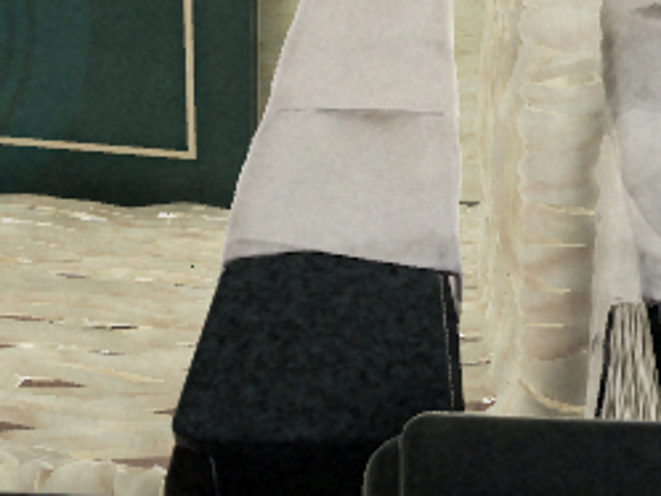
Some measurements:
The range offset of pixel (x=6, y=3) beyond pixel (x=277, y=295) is 13.5 centimeters.
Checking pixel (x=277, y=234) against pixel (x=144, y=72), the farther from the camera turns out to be pixel (x=144, y=72).
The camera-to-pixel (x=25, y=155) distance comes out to 22.3 centimeters.
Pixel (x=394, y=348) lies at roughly 7.3 centimeters from the camera.
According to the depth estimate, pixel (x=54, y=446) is 11.2 centimeters from the camera.
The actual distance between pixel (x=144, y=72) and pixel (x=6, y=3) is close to 2.7 centimeters.
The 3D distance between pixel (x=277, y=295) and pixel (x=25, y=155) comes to 15.8 centimeters.
